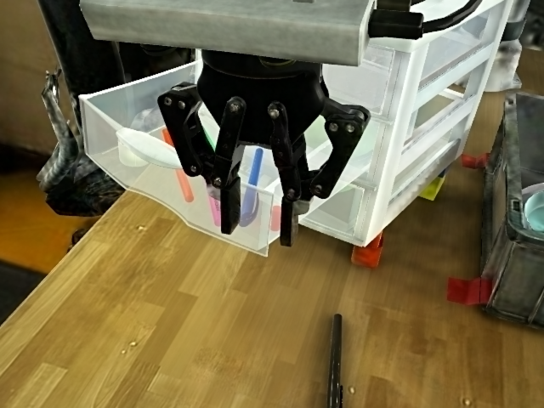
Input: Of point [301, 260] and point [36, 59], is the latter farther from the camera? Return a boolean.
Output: true
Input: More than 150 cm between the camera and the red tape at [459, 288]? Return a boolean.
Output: false
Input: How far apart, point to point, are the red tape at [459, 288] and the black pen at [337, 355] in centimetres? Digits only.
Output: 20.8
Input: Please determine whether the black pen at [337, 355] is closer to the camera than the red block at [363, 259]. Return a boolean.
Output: true
